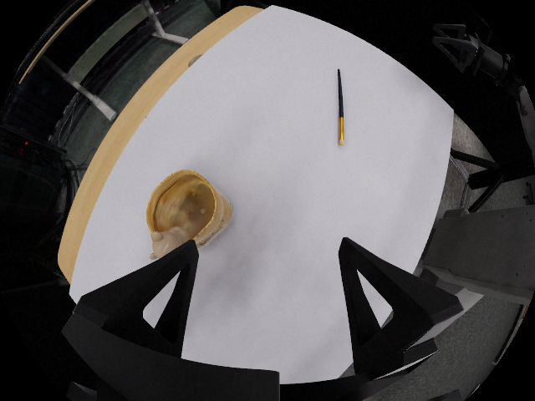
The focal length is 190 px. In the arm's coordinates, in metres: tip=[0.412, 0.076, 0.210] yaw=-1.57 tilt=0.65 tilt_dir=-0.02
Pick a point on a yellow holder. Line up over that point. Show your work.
Yellow holder: at (201, 212)
Where the gripper would land: (267, 235)
Offset right in the image ≈ -0.084 m
Offset up in the image ≈ 0.027 m
Image right, in the arm's axes = (cos(yaw), sin(yaw)) = (cos(-1.57), sin(-1.57)) = (0.001, -1.000)
Image up, in the arm's axes = (-sin(yaw), cos(yaw)) = (1.000, 0.001)
Move = offset right × image right + offset up × image up = -0.084 × (0.001, -1.000) + 0.027 × (1.000, 0.001) = (0.027, 0.084) m
Target = tip + move = (0.412, 0.076) + (0.027, 0.084) = (0.439, 0.160) m
Length of the move = √(0.027² + 0.084²) = 0.088 m
Lined up before moving (within 0.02 m)? 0.088 ≥ 0.02, so no
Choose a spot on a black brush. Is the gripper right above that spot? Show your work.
Black brush: at (339, 104)
Where the gripper would land: (267, 235)
Offset right in the image ≈ 0.108 m
Offset up in the image ≈ 0.191 m
Image right, in the arm's axes = (cos(yaw), sin(yaw)) = (cos(-1.57), sin(-1.57)) = (0.001, -1.000)
Image up, in the arm's axes = (-sin(yaw), cos(yaw)) = (1.000, 0.001)
Move = offset right × image right + offset up × image up = 0.108 × (0.001, -1.000) + 0.191 × (1.000, 0.001) = (0.191, -0.108) m
Target = tip + move = (0.412, 0.076) + (0.191, -0.108) = (0.603, -0.032) m
Length of the move = √(0.191² + (-0.108)²) = 0.219 m
Lined up (within 0.02 m)? 0.219 ≥ 0.02, so no
